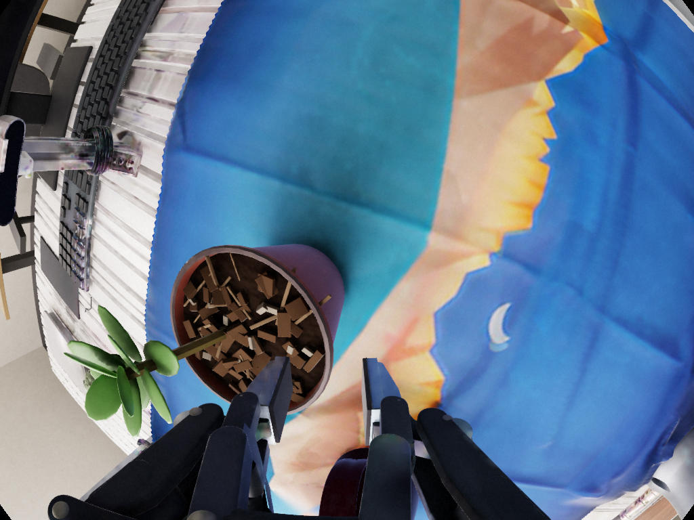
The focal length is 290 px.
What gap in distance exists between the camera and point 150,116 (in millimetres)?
255

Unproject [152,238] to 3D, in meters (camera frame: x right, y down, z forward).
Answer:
(-0.223, -0.025, 0.285)

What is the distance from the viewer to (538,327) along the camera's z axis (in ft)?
0.704

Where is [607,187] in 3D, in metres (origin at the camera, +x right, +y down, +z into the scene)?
(0.223, -0.062, 0.175)

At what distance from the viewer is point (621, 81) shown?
146 mm

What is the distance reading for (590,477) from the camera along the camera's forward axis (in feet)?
0.731

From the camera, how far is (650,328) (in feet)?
0.602

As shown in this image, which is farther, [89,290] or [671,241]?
[89,290]

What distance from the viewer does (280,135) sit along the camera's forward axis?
0.746 feet

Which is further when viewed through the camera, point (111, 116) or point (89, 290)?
point (89, 290)

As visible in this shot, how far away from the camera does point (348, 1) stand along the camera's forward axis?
0.615 ft

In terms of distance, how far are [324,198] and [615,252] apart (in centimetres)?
26.3

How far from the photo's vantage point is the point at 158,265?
0.287m

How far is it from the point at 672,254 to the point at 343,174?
346 millimetres

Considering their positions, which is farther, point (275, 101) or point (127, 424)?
point (275, 101)

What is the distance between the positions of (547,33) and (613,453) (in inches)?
19.48

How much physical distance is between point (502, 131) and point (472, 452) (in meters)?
0.217
